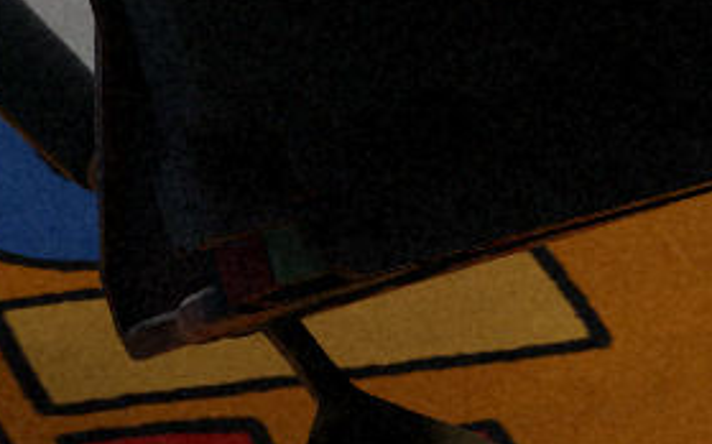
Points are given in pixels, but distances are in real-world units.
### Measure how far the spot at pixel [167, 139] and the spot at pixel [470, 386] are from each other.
185 millimeters.

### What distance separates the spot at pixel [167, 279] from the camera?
592 millimeters.

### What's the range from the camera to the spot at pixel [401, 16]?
513 millimeters.

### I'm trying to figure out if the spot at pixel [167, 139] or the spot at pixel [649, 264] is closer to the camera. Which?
The spot at pixel [167, 139].

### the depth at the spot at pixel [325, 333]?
698 millimeters.

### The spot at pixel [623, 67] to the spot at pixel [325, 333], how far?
176 millimeters.

